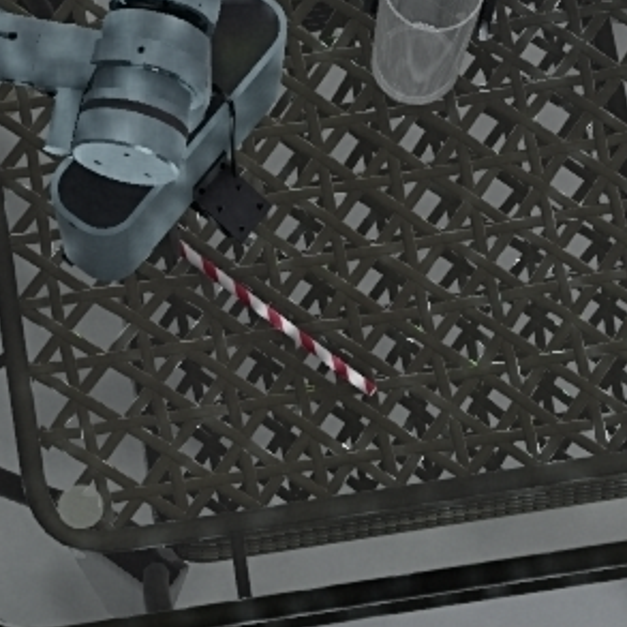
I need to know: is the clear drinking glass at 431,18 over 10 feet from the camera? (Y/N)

N

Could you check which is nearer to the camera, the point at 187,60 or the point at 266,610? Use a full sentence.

Comparing the point at 187,60 and the point at 266,610, the smaller distance from the camera belongs to the point at 187,60.

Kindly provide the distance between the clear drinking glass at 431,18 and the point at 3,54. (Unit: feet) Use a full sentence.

The point at 3,54 lies at a distance from the clear drinking glass at 431,18 of about 1.4 feet.

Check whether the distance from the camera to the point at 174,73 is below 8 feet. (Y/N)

Y

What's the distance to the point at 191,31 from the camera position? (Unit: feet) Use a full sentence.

The point at 191,31 has a depth from the camera of 4.5 feet.

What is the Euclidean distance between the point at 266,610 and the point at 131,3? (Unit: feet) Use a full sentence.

distance from the point at 266,610 to the point at 131,3 is roughly 1.4 feet

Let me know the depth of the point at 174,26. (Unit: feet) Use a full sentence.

The point at 174,26 lies at roughly 4.5 feet from the camera.

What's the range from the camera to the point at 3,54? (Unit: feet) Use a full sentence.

Relative to the camera, the point at 3,54 sits at a depth of 4.5 feet.

